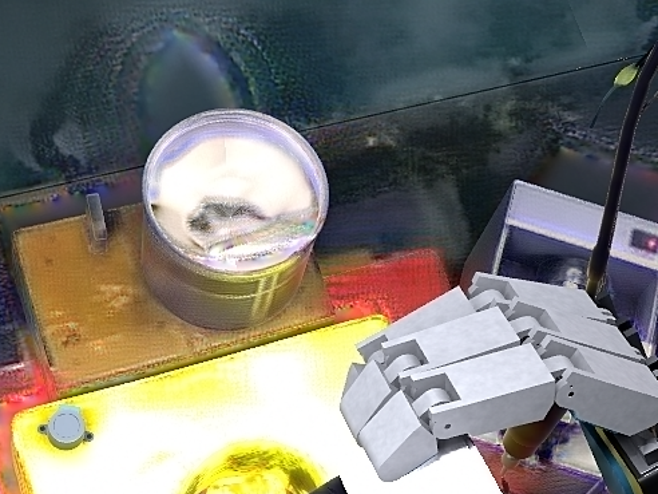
<question>So how far away from us is the screwdriver cord near (602, 249) in this picture? Answer in a sentence.</question>
<answer>The camera sees the screwdriver cord near (602, 249) at a depth of 3.3 feet.</answer>
<question>Could you tell me the width of the grease tub? Answer in a sentence.</question>
<answer>For the grease tub, the width is 0.4 feet.</answer>
